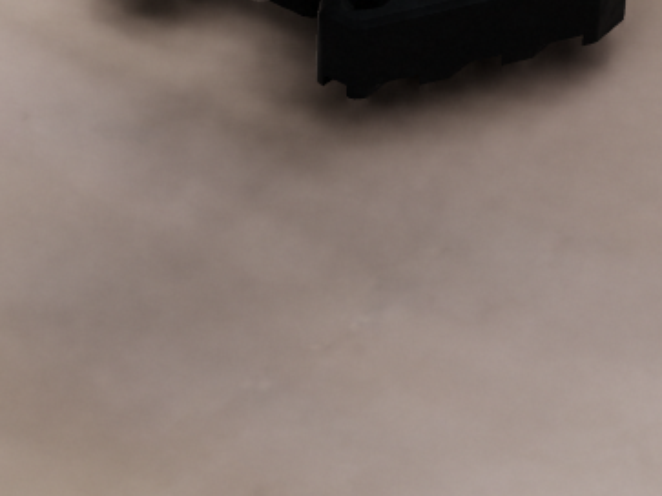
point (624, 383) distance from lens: 18.1 inches
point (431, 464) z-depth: 17.5 inches
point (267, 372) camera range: 18.1 inches
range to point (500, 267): 19.0 inches
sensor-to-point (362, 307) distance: 18.6 inches
